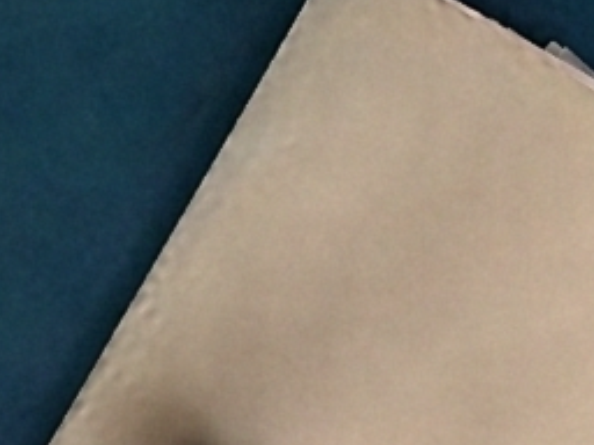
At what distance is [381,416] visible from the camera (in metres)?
0.251

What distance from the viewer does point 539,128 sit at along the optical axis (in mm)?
241

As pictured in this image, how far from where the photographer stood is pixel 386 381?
0.249 metres

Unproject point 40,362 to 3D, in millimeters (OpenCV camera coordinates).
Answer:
(-64, 35, 251)

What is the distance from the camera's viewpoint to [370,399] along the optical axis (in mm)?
250

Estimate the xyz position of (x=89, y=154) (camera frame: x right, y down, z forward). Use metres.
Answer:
(-0.051, -0.017, 0.243)

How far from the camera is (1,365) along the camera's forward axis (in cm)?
25.0

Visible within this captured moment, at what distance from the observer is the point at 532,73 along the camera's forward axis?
239 millimetres

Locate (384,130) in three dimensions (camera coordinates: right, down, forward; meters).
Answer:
(0.021, -0.022, 0.239)

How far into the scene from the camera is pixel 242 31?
24.0 centimetres

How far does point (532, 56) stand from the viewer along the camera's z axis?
0.238 meters

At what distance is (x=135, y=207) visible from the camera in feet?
0.807
